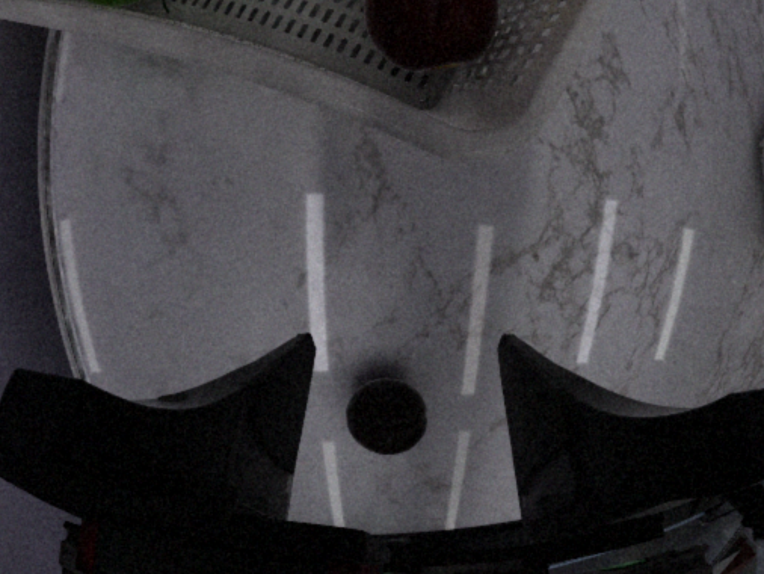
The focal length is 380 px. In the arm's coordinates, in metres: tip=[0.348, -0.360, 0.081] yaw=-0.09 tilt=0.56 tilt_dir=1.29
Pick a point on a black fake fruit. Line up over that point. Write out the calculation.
Black fake fruit: pixel (387, 422)
Where the gripper would land: (387, 259)
Offset right in the image: about -0.004 m
Offset up in the image: about -0.097 m
Image right, in the arm's axes = (cos(yaw), sin(yaw)) = (cos(-0.09), sin(-0.09)) = (0.996, -0.090)
Image up, in the arm's axes = (-sin(yaw), cos(yaw)) = (0.090, 0.996)
Move = offset right * image right + offset up * image up = -0.004 * (0.996, -0.090) + (-0.097) * (0.090, 0.996) = (-0.013, -0.096) m
Target = tip + move = (0.348, -0.360) + (-0.013, -0.096) = (0.335, -0.456) m
Distance to move = sqrt((-0.013)^2 + (-0.096)^2) = 0.097 m
Lined up to begin with (within 0.02 m)? 0.097 >= 0.02, so no
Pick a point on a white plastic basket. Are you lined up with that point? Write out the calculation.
White plastic basket: pixel (234, 53)
Where the gripper would land: (387, 259)
Offset right in the image: about -0.067 m
Offset up in the image: about 0.108 m
Image right, in the arm's axes = (cos(yaw), sin(yaw)) = (cos(-0.09), sin(-0.09)) = (0.996, -0.090)
Image up, in the arm's axes = (-sin(yaw), cos(yaw)) = (0.090, 0.996)
Move = offset right * image right + offset up * image up = -0.067 * (0.996, -0.090) + 0.108 * (0.090, 0.996) = (-0.057, 0.114) m
Target = tip + move = (0.348, -0.360) + (-0.057, 0.114) = (0.291, -0.246) m
Distance to move = sqrt((-0.057)^2 + 0.114^2) = 0.127 m
Lined up (within 0.02 m)? 0.127 >= 0.02, so no
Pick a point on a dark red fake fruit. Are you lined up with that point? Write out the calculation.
Dark red fake fruit: pixel (428, 9)
Where the gripper would land: (387, 259)
Offset right in the image: about 0.011 m
Offset up in the image: about 0.140 m
Image right, in the arm's axes = (cos(yaw), sin(yaw)) = (cos(-0.09), sin(-0.09)) = (0.996, -0.090)
Image up, in the arm's axes = (-sin(yaw), cos(yaw)) = (0.090, 0.996)
Move = offset right * image right + offset up * image up = 0.011 * (0.996, -0.090) + 0.140 * (0.090, 0.996) = (0.024, 0.138) m
Target = tip + move = (0.348, -0.360) + (0.024, 0.138) = (0.372, -0.222) m
Distance to move = sqrt(0.024^2 + 0.138^2) = 0.140 m
Lined up (within 0.02 m)? 0.140 >= 0.02, so no
